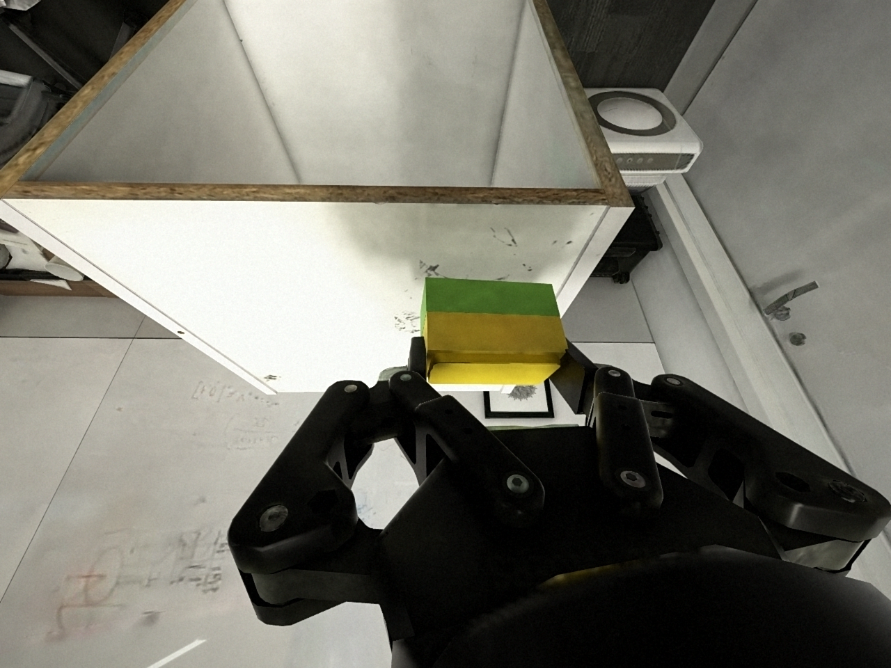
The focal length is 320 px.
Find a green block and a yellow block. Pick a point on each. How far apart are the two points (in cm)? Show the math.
Green block: at (478, 292), depth: about 15.2 cm
Yellow block: at (479, 341), depth: about 13.9 cm
Offset in the image plane: about 2.3 cm
Depth offset = 15.2 - 13.9 = 1.3 cm
Straight-line distance = sqrt(offset in the image plane^2 + depth offset^2) = sqrt(2.3^2 + 1.3^2) = 2.6 cm
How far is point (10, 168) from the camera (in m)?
0.158
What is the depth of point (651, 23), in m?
1.159
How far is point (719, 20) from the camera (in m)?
1.151
